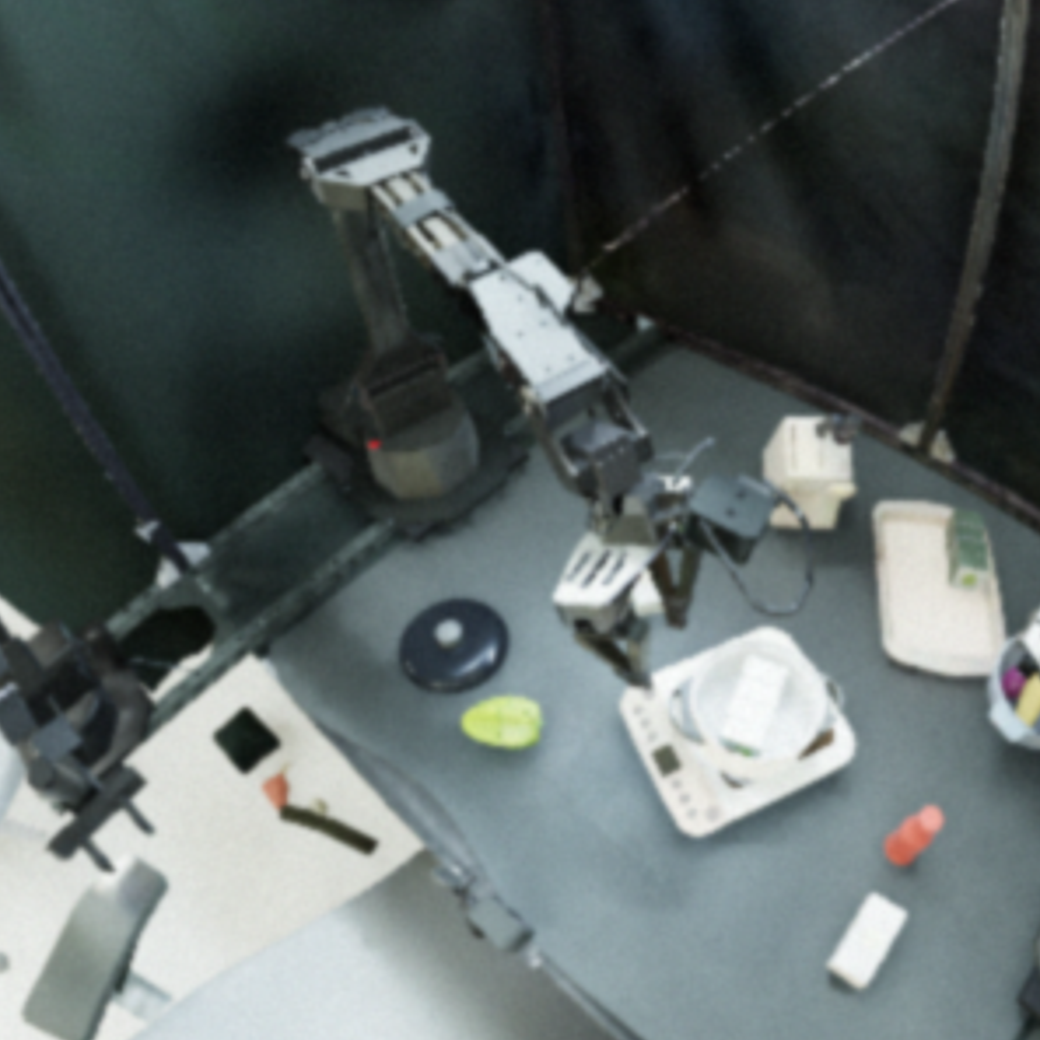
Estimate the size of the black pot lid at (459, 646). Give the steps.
True span ~ 11.2 cm
Opposite edges: (399, 646), (507, 646)
Apparent span = 507 - 399 = 108 px
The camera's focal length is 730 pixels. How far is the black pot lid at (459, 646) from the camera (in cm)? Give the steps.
Distance = focal length * true span / apparent span = 730 * 11.2 / 108 = 75.7 cm
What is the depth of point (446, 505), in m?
0.84
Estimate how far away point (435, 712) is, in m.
0.71
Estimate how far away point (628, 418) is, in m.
0.45
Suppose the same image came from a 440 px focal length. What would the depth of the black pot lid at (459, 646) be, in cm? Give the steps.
Distance = focal length * true span / apparent span = 440 * 11.2 / 108 = 45.6 cm
